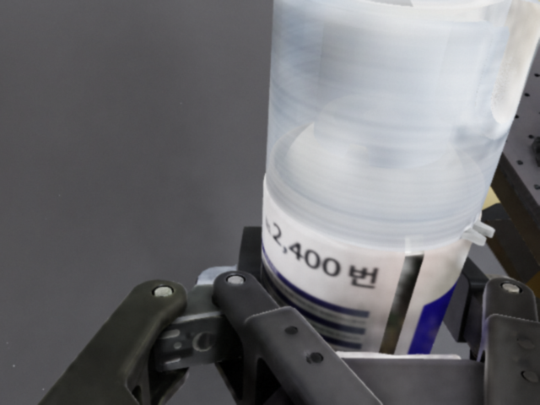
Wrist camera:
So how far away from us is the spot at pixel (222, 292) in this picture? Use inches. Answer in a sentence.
That's 4.5 inches.

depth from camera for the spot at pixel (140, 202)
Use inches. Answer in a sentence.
The spot at pixel (140, 202) sits about 16.0 inches away.

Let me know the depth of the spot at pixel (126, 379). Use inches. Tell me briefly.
3.4 inches, roughly.

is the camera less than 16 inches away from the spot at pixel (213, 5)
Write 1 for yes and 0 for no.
0

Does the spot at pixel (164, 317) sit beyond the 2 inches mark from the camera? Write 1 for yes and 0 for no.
1

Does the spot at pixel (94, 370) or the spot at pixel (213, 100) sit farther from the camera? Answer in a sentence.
It's the spot at pixel (213, 100).

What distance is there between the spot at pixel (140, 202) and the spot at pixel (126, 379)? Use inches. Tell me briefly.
Roughly 13.1 inches in a straight line.

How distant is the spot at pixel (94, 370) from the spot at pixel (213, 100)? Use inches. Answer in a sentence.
It comes to 17.1 inches.

